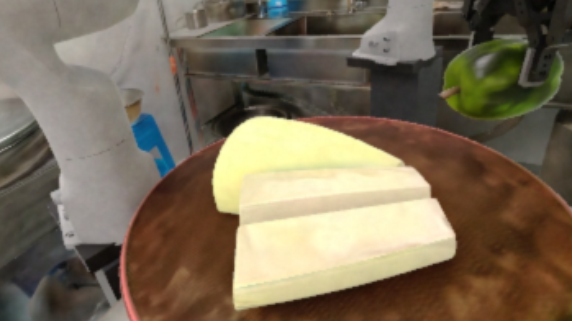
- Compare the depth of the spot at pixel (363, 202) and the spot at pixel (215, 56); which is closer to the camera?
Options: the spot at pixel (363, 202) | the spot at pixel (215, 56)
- the spot at pixel (363, 202)
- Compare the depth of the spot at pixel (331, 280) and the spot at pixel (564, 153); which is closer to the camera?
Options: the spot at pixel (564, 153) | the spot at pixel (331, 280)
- the spot at pixel (331, 280)
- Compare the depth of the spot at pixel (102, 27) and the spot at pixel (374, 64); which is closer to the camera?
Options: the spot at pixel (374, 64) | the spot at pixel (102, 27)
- the spot at pixel (102, 27)
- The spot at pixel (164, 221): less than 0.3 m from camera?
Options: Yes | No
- No
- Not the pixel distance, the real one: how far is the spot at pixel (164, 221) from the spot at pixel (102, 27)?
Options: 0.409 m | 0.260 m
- 0.260 m
